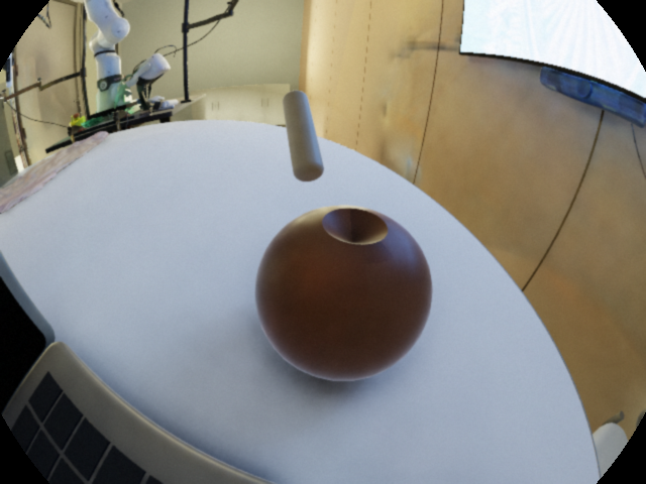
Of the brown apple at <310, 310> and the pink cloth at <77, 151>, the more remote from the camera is the pink cloth.
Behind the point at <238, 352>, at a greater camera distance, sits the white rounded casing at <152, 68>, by 50 centimeters.
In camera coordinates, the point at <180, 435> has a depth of 6 centimeters.
